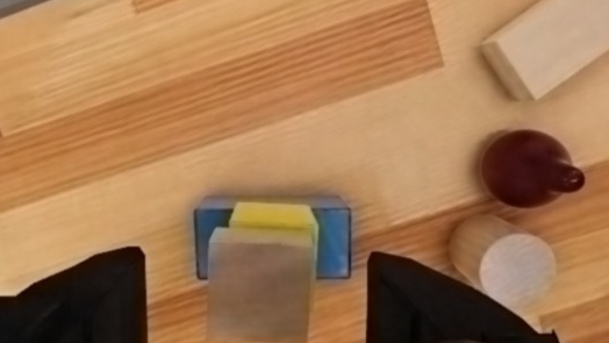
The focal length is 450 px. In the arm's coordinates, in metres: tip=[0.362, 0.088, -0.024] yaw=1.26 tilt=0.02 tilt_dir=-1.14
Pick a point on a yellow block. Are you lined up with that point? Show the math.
Yellow block: pixel (264, 218)
Where the gripper would land: (258, 275)
Gap right in the picture ≈ 0.002 m
Gap up in the picture ≈ 0.011 m
Picture right, in the arm's axes = (cos(yaw), sin(yaw)) = (cos(1.26), sin(1.26)) = (0.306, 0.952)
Picture up, in the arm's axes = (-sin(yaw), cos(yaw)) = (-0.952, 0.306)
Move = gap right * picture right + gap up * picture up = 0.002 * (0.306, 0.952) + 0.011 * (-0.952, 0.306) = (-0.010, 0.005) m
Goal = tip + move = (0.362, 0.088) + (-0.010, 0.005) = (0.352, 0.093) m
Length of the move = sqrt((-0.010)^2 + 0.005^2) = 0.011 m
Lined up (within 0.02 m)? 0.011 < 0.02, so yes
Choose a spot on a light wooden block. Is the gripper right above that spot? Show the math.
Light wooden block: pixel (273, 264)
Where the gripper would land: (258, 275)
Gap right in the picture ≈ 0.005 m
Gap up in the picture ≈ 0.003 m
Picture right, in the arm's axes = (cos(yaw), sin(yaw)) = (cos(1.26), sin(1.26)) = (0.306, 0.952)
Picture up, in the arm's axes = (-sin(yaw), cos(yaw)) = (-0.952, 0.306)
Move = gap right * picture right + gap up * picture up = 0.005 * (0.306, 0.952) + 0.003 * (-0.952, 0.306) = (-0.001, 0.006) m
Goal = tip + move = (0.362, 0.088) + (-0.001, 0.006) = (0.361, 0.094) m
Length of the move = sqrt((-0.001)^2 + 0.006^2) = 0.006 m
Lined up (within 0.02 m)? 0.006 < 0.02, so yes
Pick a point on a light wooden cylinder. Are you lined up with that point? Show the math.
Light wooden cylinder: pixel (508, 280)
Where the gripper would land: (258, 275)
Gap right in the picture ≈ 0.093 m
Gap up in the picture ≈ -0.019 m
Picture right, in the arm's axes = (cos(yaw), sin(yaw)) = (cos(1.26), sin(1.26)) = (0.306, 0.952)
Picture up, in the arm's axes = (-sin(yaw), cos(yaw)) = (-0.952, 0.306)
Move = gap right * picture right + gap up * picture up = 0.093 * (0.306, 0.952) + (-0.019) * (-0.952, 0.306) = (0.047, 0.083) m
Goal = tip + move = (0.362, 0.088) + (0.047, 0.083) = (0.409, 0.171) m
Length of the move = sqrt(0.047^2 + 0.083^2) = 0.095 m
Lined up (within 0.02 m)? 0.095 >= 0.02, so no
